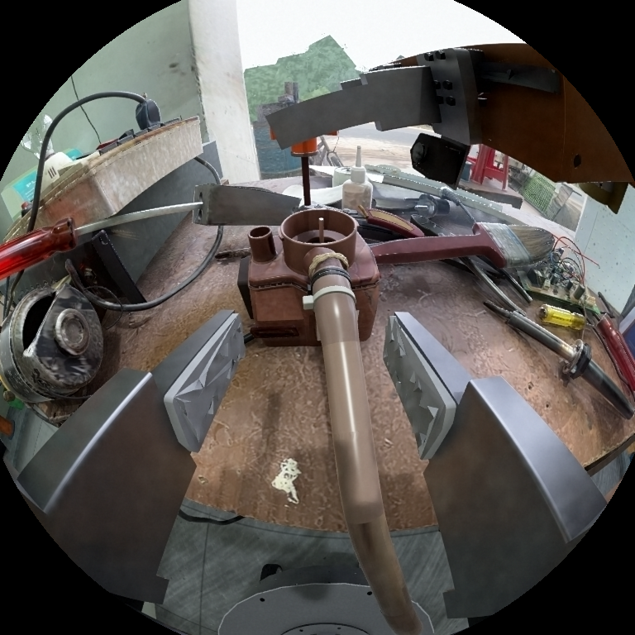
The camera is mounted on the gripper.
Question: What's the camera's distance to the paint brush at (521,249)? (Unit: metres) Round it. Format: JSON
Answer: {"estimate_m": 0.18}

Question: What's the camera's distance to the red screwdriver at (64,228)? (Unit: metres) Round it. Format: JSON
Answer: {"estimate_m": 0.09}

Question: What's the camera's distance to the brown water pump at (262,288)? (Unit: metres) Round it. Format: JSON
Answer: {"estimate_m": 0.14}

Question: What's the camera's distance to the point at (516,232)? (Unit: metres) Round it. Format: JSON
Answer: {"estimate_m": 0.19}

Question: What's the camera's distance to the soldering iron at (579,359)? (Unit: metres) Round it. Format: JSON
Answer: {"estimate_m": 0.11}

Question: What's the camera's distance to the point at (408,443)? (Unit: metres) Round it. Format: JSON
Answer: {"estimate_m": 0.12}

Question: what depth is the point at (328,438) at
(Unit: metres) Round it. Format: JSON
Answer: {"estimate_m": 0.12}

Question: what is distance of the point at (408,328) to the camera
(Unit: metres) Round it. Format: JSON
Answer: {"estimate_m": 0.06}

